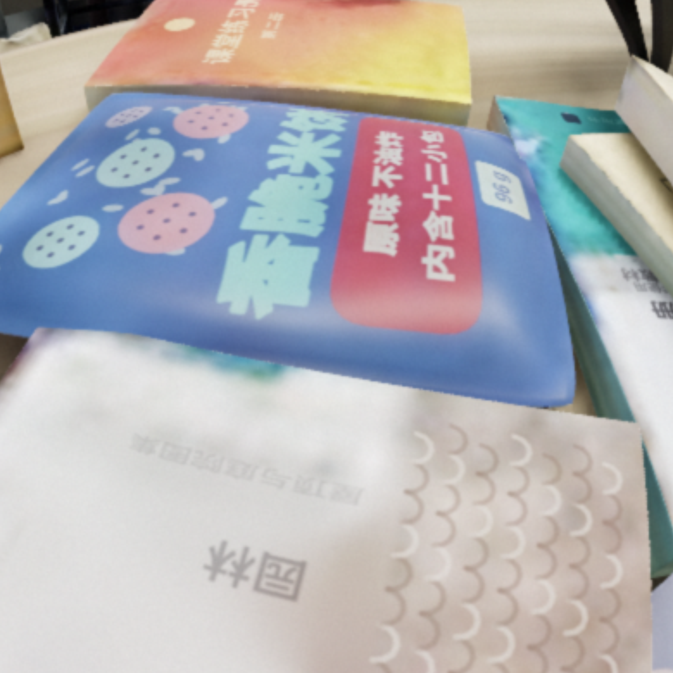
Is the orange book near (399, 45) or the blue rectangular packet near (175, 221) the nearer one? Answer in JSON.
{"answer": "blue rectangular packet"}
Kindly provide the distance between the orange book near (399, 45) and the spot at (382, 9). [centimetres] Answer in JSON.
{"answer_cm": 6.5}
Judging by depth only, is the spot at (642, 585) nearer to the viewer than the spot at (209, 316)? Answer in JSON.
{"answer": true}
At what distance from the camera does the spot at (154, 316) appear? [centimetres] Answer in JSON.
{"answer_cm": 20.4}
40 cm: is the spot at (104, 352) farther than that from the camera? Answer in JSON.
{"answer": false}
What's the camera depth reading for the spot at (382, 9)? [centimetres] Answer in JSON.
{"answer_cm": 38.4}
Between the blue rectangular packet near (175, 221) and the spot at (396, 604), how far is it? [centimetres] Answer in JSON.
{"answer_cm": 16.0}
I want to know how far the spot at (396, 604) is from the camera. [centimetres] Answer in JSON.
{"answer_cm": 14.7}
